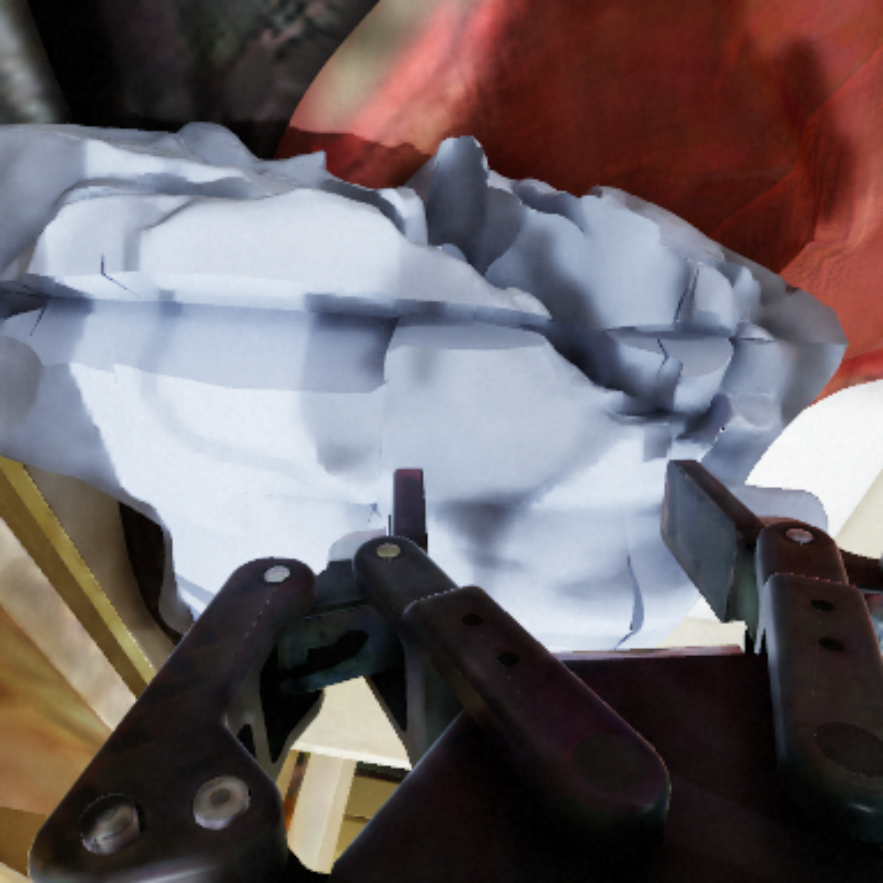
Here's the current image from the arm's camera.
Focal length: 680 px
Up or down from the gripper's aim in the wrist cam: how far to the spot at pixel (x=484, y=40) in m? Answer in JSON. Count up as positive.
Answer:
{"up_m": 0.110}
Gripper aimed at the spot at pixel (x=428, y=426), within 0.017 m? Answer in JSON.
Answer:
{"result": false}
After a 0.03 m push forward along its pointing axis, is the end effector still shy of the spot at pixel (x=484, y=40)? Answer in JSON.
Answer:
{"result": true}
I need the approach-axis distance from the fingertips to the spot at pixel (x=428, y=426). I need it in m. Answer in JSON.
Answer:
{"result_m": 0.016}
